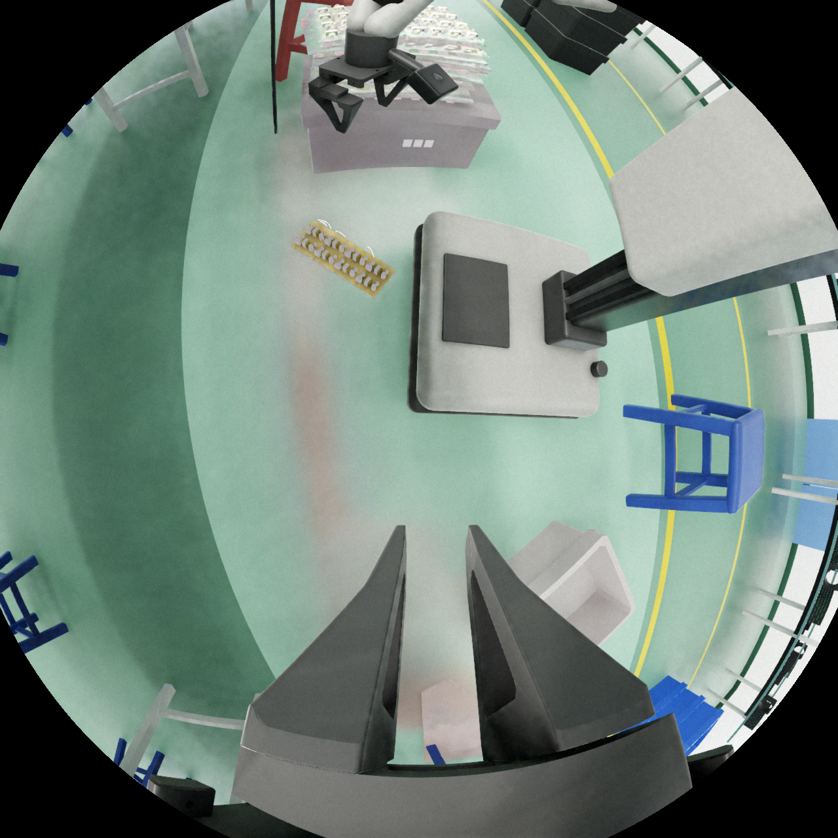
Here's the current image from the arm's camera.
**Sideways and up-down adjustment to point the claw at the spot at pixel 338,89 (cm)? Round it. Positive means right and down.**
[-9, -30]

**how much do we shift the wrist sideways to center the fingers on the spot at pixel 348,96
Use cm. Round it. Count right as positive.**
-8

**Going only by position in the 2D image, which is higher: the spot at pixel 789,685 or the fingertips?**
the fingertips

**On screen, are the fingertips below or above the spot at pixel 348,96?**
below

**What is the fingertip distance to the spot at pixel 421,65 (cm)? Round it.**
41

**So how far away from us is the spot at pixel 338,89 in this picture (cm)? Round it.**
20

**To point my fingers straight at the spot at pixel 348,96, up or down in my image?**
up

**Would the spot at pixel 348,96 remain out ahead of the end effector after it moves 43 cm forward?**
no

